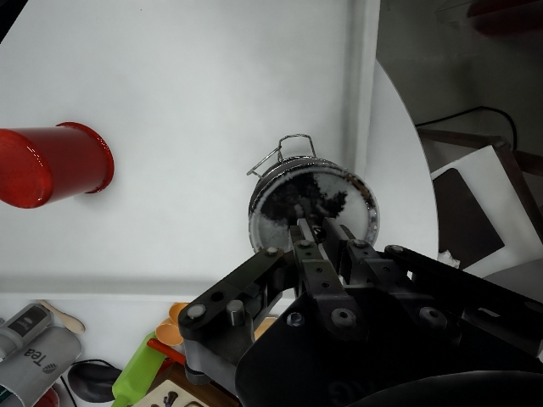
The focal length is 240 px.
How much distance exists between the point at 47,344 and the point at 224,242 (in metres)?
0.353

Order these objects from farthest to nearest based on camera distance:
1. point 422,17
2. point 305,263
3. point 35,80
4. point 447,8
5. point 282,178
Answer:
point 422,17, point 447,8, point 35,80, point 282,178, point 305,263

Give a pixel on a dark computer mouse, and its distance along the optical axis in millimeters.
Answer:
[82,380], 420 millimeters

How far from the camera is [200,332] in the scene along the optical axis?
73 millimetres

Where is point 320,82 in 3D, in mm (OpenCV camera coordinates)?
(52, -129, 254)

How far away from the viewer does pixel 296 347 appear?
0.225 ft

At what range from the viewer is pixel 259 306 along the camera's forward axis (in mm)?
102

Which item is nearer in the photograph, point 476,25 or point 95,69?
point 95,69

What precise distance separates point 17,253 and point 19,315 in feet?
0.342

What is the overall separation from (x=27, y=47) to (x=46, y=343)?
1.424 feet

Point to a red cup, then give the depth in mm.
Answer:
[25,154], 222 mm

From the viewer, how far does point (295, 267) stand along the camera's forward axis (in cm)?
11.6

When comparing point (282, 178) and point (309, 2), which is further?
point (309, 2)

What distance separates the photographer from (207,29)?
24.7 centimetres

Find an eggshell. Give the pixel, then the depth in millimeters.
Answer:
[172, 336], 380 millimeters

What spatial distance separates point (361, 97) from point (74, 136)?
0.314 meters

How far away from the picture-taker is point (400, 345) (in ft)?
0.226

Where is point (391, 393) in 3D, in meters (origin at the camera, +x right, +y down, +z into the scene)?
(0.018, 0.029, 0.036)

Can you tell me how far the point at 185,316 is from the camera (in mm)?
77

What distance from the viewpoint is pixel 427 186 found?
28.5 centimetres
